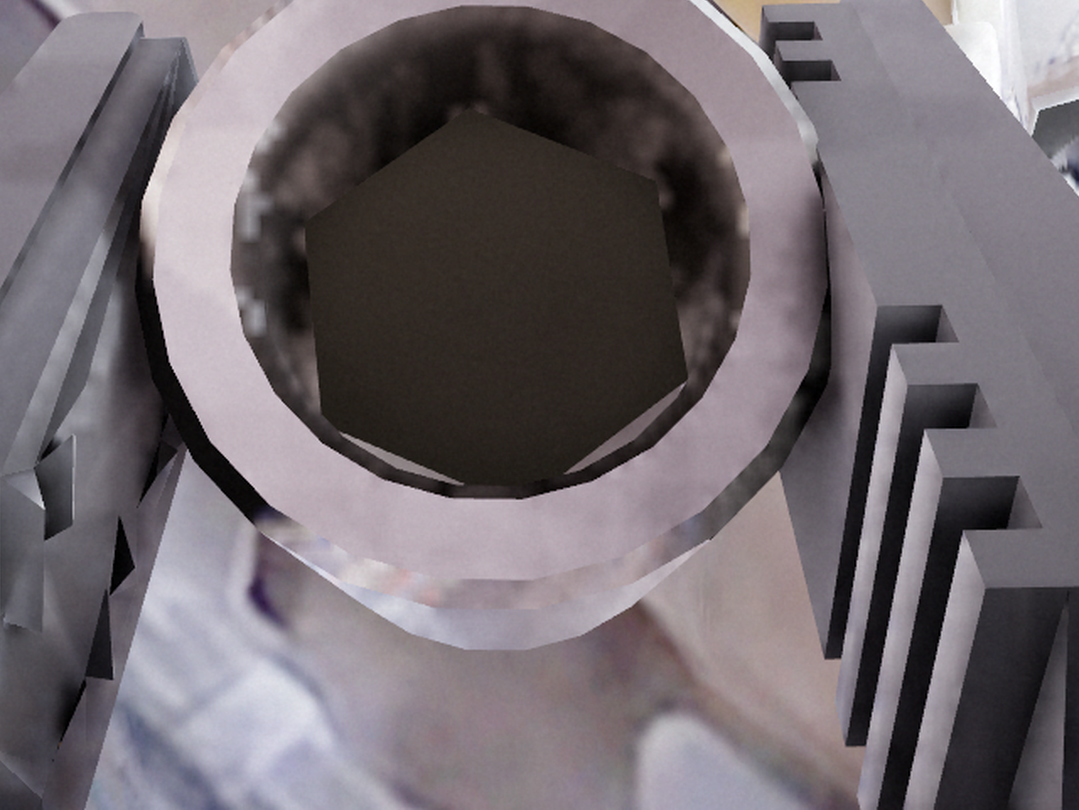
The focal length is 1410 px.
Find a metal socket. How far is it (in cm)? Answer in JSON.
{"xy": [594, 358], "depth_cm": 5.7}
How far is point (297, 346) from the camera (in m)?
0.06
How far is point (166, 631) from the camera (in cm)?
18.4
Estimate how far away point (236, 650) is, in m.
0.19
